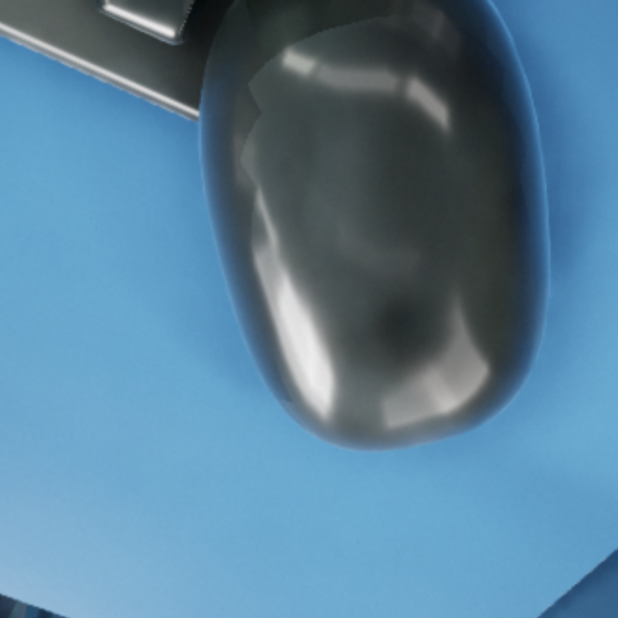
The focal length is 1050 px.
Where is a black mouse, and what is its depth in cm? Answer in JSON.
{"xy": [423, 115], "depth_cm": 15.2}
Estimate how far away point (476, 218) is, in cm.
16.2
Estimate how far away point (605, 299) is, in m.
0.22
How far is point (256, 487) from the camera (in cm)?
26.6
